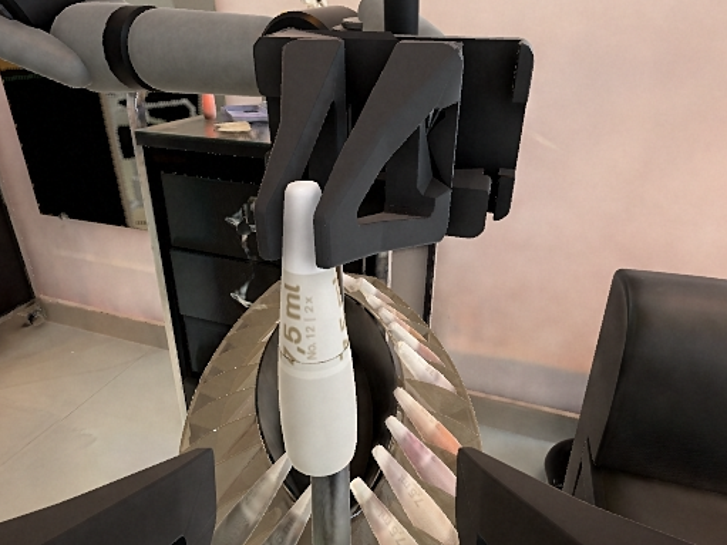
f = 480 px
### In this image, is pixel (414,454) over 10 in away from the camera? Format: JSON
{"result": true}

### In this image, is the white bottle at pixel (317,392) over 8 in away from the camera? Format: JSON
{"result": false}

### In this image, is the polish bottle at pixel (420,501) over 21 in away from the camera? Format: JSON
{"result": false}

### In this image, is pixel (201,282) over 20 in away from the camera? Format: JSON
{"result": true}

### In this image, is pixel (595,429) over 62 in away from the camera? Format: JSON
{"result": false}

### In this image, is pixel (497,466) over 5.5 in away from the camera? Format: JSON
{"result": false}

